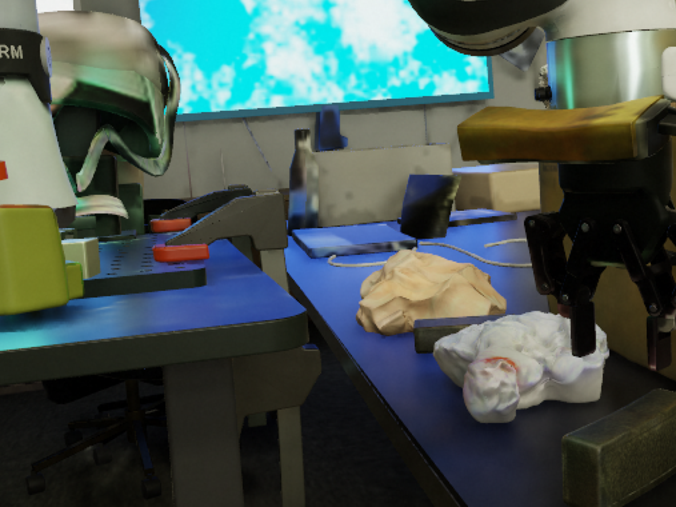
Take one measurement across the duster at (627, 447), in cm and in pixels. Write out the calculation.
Physical size ≈ 5.9 cm
Edge pixels: (609, 413), (649, 490)
Apparent size = √((649 − 609)² + (490 − 413)²) = 87 px
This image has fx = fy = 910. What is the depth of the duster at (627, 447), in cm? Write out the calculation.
Distance = focal length × physical size ÷ apparent size = 910 × 5.9 ÷ 87 = 61.7 cm
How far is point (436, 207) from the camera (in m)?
2.140
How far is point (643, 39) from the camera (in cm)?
56.7
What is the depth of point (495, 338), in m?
0.847
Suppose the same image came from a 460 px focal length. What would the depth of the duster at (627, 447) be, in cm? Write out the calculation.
Distance = focal length × physical size ÷ apparent size = 460 × 5.9 ÷ 87 = 31.2 cm
